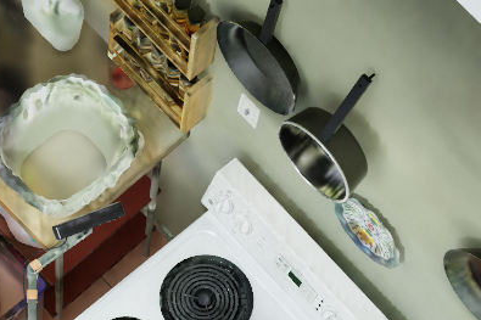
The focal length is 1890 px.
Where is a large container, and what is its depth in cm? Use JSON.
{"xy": [63, 172], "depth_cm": 503.0}
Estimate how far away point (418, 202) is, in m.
4.229
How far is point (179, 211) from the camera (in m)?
5.651
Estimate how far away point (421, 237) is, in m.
4.345
